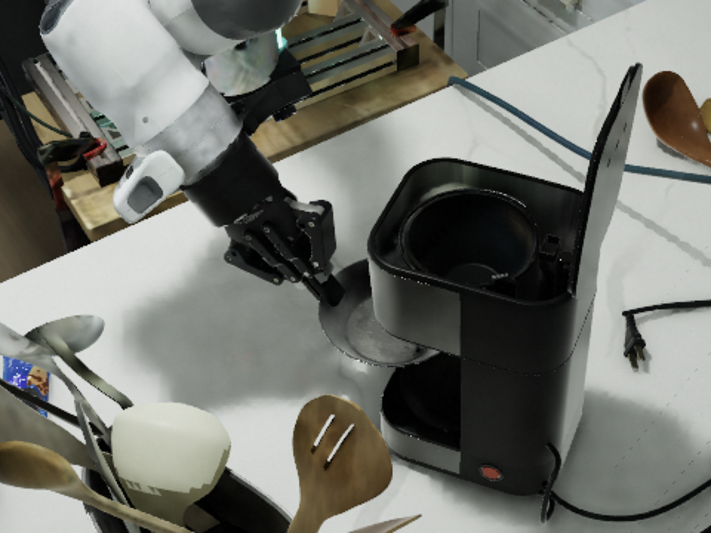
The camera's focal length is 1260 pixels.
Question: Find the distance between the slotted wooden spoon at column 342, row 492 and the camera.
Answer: Around 33.7 inches

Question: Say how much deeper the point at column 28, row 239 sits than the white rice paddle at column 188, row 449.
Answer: Around 68.7 inches

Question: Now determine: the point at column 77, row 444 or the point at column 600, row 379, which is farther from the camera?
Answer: The point at column 600, row 379

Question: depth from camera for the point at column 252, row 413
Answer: Around 47.0 inches

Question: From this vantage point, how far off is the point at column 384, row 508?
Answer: Around 43.8 inches

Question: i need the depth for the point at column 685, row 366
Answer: Around 47.6 inches

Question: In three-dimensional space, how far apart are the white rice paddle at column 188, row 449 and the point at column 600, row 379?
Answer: Around 17.2 inches

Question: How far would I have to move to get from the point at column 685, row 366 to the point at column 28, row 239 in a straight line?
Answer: Around 71.4 inches

